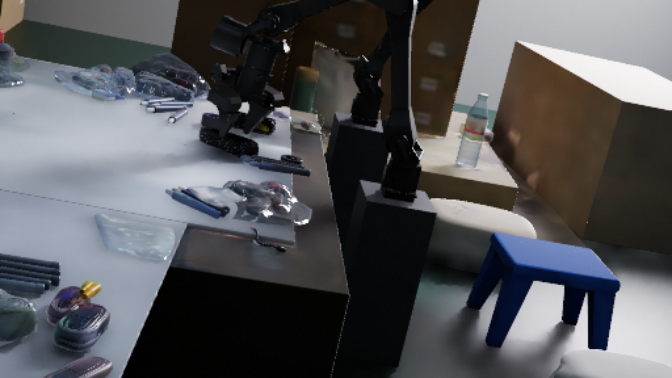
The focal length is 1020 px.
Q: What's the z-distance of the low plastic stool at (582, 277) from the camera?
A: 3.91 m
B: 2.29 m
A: B
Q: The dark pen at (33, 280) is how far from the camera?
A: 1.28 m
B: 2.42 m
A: A
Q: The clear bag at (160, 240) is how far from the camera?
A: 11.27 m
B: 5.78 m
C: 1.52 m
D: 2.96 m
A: C
